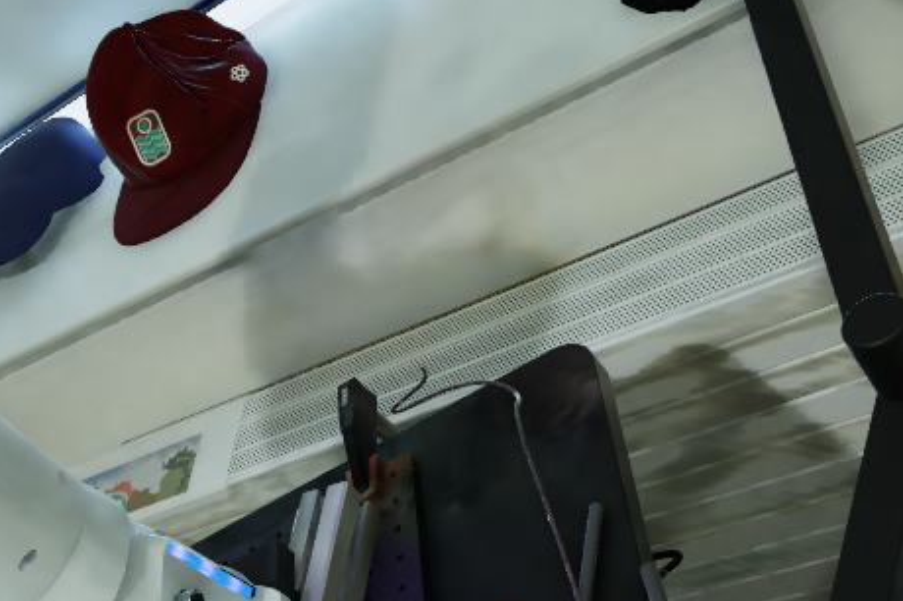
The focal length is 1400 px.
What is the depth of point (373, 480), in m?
0.961
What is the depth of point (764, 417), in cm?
118.8
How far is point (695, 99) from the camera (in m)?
1.102
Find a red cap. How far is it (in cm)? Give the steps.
Location: (163, 118)
Endpoints: (98, 140), (260, 104)
Apparent size = sqrt((260 - 98)**2 + (140 - 104)**2) = 166 px
Real size ~ 16.8 cm
Distance from the camera = focal length * real size / apparent size = 1400 * 16.8 / 166 = 141.7 cm
